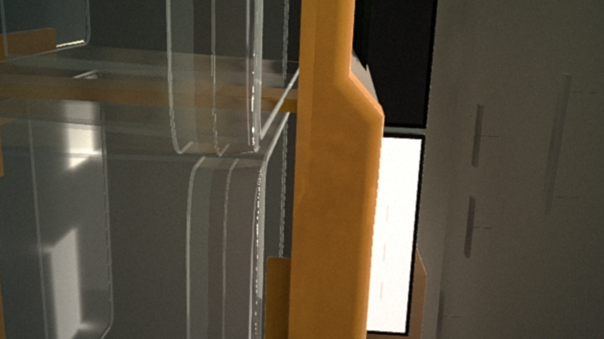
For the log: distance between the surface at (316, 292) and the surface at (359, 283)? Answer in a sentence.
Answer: Between the surface at (316, 292) and the surface at (359, 283), the distance is 1.1 centimetres.
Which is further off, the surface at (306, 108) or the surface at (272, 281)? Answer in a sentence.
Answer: When the surface at (306, 108) and the surface at (272, 281) are compared by camera distance, the farther is the surface at (272, 281).
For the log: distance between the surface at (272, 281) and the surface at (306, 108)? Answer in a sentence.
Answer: Between the surface at (272, 281) and the surface at (306, 108), the distance is 5.2 centimetres.
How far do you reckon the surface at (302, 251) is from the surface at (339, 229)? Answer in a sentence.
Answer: A string stretched from the surface at (302, 251) to the surface at (339, 229) would measure 1.1 centimetres.
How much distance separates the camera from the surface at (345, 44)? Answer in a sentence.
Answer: Relative to the camera, the surface at (345, 44) sits at a depth of 13.4 centimetres.
